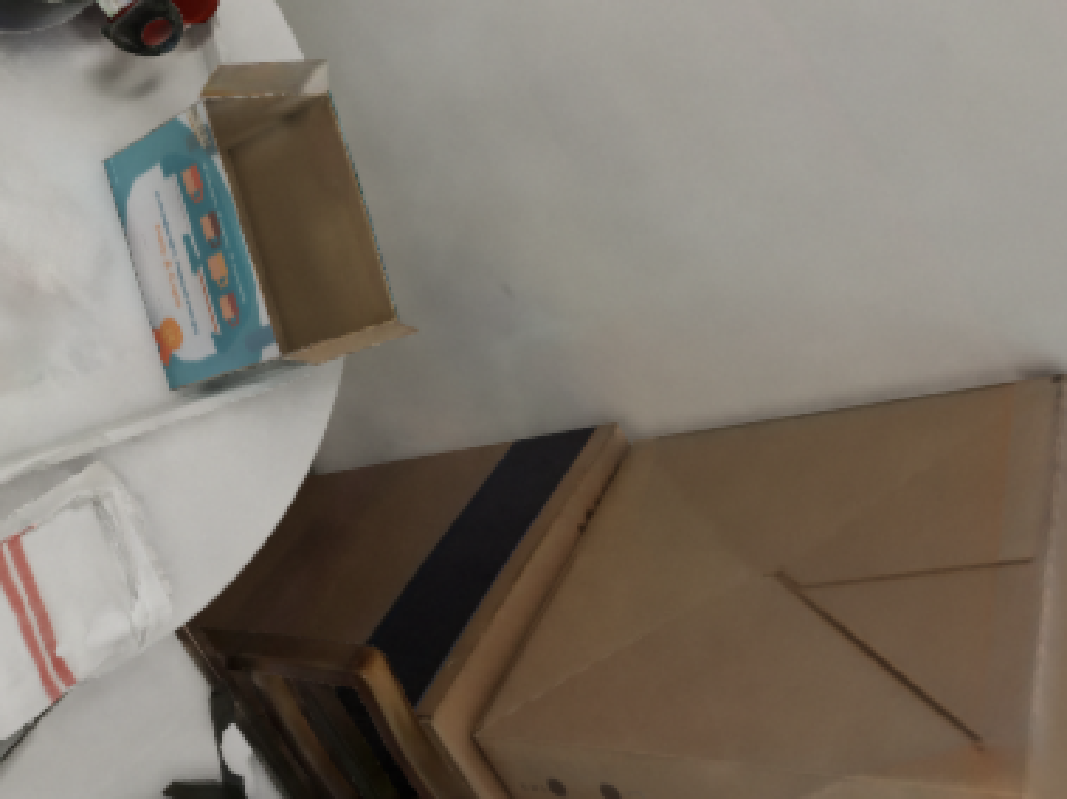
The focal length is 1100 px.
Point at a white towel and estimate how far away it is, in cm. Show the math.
Pixel: (9, 603)
Opposite edges: (1, 520), (90, 672)
Apparent size = sqrt((90 - 1)^2 + (672 - 520)^2) = 176 px
True size: about 14.7 cm
Distance = focal length * true size / apparent size = 1100 * 14.7 / 176 = 91.9 cm
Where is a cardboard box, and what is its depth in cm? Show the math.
Pixel: (263, 279)
Opposite edges: (132, 260), (360, 184)
Apparent size = sqrt((360 - 132)^2 + (260 - 184)^2) = 240 px
True size: about 22.7 cm
Distance = focal length * true size / apparent size = 1100 * 22.7 / 240 = 104.0 cm
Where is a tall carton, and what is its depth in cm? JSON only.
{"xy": [924, 623], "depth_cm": 100.4}
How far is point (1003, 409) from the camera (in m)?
1.196
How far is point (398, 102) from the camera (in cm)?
149.9
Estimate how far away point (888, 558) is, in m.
1.099
